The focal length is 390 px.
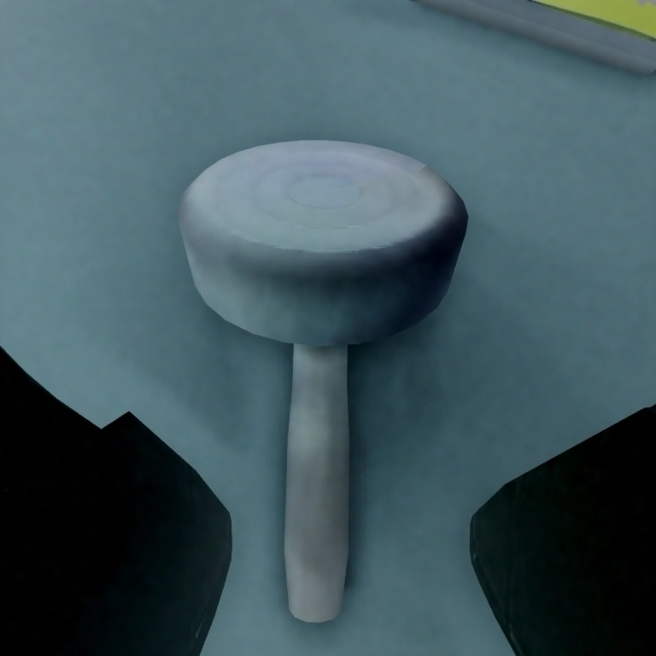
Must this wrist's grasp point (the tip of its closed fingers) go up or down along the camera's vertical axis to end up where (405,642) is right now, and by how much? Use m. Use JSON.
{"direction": "down", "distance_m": 0.047}

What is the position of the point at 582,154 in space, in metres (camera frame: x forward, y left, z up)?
(0.161, -0.106, 0.072)

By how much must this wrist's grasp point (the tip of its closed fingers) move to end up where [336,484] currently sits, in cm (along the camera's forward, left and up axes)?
(1.4, 0.2, -0.2)

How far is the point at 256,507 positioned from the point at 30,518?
0.305 feet

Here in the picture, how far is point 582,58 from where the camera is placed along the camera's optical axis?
0.180 meters

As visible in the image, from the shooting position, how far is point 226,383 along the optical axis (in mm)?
126

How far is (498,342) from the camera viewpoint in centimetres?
13.4

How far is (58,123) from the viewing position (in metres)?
0.159

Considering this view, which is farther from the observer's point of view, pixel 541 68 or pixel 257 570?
pixel 541 68

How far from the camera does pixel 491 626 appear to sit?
0.351 ft

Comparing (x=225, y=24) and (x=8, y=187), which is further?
(x=225, y=24)

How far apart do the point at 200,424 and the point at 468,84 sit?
17.9cm

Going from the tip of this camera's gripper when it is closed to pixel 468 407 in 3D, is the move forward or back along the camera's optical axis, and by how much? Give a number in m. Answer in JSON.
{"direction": "forward", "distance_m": 0.041}

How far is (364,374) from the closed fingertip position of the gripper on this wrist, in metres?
0.050

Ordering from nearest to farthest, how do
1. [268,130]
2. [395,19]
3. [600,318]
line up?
1. [600,318]
2. [268,130]
3. [395,19]

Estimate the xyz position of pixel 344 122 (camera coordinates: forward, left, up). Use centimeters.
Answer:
(16.3, -0.7, 8.6)

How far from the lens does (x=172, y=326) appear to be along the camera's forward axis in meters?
0.132

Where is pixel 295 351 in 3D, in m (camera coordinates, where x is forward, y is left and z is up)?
(0.107, 0.009, -0.006)

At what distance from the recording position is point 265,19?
182 mm

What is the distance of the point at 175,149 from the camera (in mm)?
156

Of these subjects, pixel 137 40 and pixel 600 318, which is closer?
pixel 600 318

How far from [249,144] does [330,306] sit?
10.7 cm

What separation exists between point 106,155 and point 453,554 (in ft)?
0.615

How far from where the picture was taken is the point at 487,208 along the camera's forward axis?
15.1 centimetres

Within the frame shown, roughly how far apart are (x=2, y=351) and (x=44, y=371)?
11.6 cm

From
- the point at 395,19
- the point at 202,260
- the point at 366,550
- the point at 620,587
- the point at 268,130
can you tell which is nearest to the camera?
the point at 620,587

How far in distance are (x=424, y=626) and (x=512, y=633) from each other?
0.166 feet
